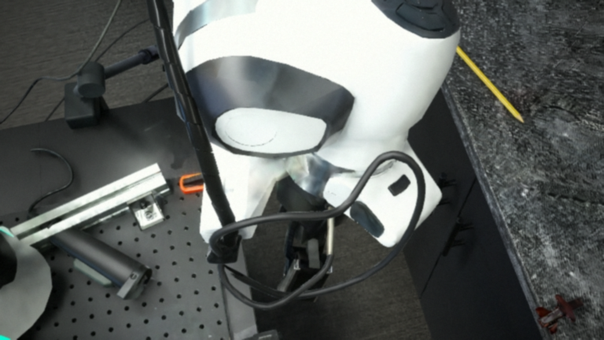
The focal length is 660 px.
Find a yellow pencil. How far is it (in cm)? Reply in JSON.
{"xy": [463, 56], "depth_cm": 100.1}
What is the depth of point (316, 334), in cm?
168.8
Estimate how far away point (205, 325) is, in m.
0.932
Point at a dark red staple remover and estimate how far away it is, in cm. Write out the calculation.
Location: (568, 307)
Edges: (540, 325), (579, 298)
Apparent size = √((579 − 540)² + (325 − 298)²) = 47 px
Physical size ≈ 5.9 cm
Depth = focal length × physical size / apparent size = 660 × 5.9 / 47 = 82.9 cm
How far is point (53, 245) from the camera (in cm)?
99.0
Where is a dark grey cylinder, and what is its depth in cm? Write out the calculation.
Location: (97, 268)
Edges: (52, 236), (144, 288)
Apparent size = √((144 − 52)² + (288 − 236)²) = 106 px
Physical size ≈ 15.8 cm
Depth = focal length × physical size / apparent size = 660 × 15.8 / 106 = 98.4 cm
